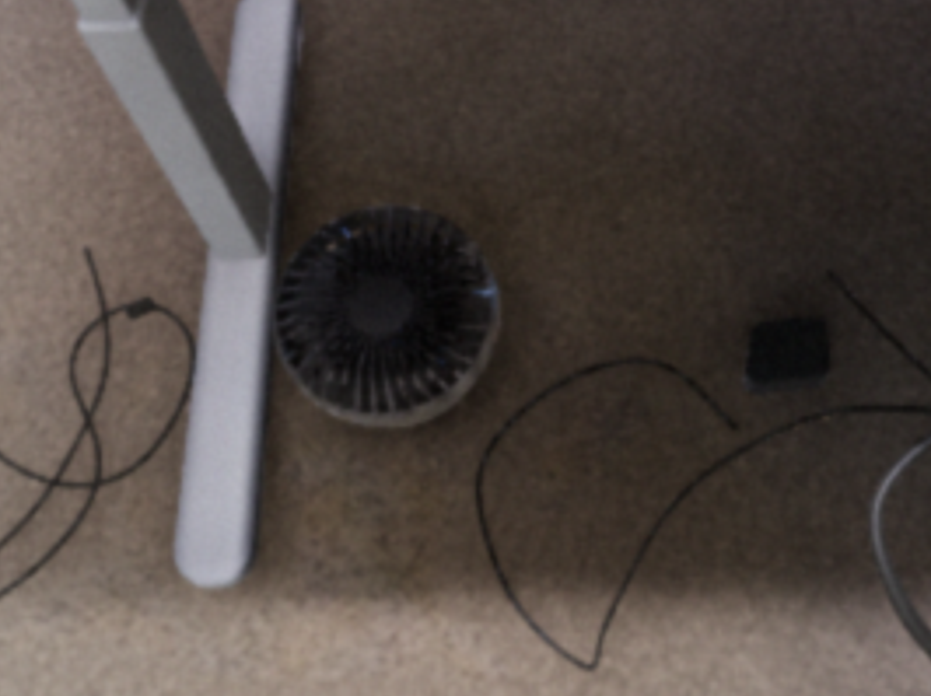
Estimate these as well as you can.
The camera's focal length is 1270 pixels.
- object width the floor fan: 21.3 cm
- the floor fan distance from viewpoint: 112.9 cm
